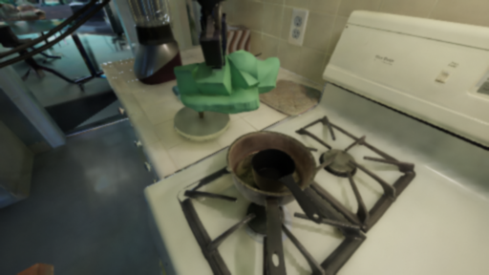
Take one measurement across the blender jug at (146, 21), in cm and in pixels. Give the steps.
Real span ≈ 11.3 cm
Edge pixels: (134, 24), (168, 16)
Span in pixels = √((168 - 134)² + (24 - 16)²) = 35 px
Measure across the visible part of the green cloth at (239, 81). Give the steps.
Real span ≈ 17.8 cm
Edge pixels: (180, 96), (277, 72)
Span in pixels = √((277 - 180)² + (96 - 72)²) = 100 px
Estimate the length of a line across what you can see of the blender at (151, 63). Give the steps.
Real span ≈ 17.0 cm
Edge pixels: (133, 65), (181, 61)
Span in pixels = √((181 - 133)² + (65 - 61)²) = 48 px
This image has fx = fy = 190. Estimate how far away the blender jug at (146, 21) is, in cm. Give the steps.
Depth = focal length · real span / span in pixels = 190 · 11.3 / 35 = 61.3 cm
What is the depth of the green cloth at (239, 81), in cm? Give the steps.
Depth = focal length · real span / span in pixels = 190 · 17.8 / 100 = 33.8 cm
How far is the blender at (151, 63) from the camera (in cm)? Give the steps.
Depth = focal length · real span / span in pixels = 190 · 17.0 / 48 = 67.3 cm
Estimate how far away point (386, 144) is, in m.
0.496
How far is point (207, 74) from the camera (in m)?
0.320
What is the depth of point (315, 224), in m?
0.353
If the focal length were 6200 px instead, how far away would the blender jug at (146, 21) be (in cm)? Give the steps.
Depth = focal length · real span / span in pixels = 6200 · 11.3 / 35 = 2001.7 cm
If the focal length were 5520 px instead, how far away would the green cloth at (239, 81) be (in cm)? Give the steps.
Depth = focal length · real span / span in pixels = 5520 · 17.8 / 100 = 982.6 cm
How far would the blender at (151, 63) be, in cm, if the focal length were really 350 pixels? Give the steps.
Depth = focal length · real span / span in pixels = 350 · 17.0 / 48 = 124.0 cm
